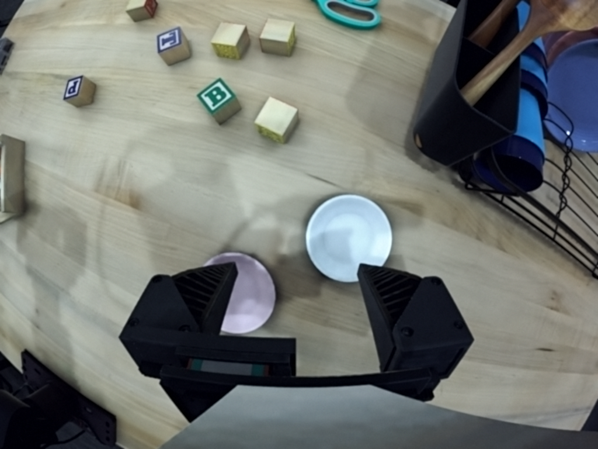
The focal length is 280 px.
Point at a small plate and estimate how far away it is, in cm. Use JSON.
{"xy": [341, 249], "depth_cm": 25.9}
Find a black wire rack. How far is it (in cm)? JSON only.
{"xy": [551, 216], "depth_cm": 17.2}
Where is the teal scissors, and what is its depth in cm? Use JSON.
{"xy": [351, 4], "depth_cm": 26.0}
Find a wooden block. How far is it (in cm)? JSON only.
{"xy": [177, 46], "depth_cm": 24.0}
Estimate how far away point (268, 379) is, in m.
0.087
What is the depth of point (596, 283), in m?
0.269
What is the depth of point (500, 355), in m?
0.268
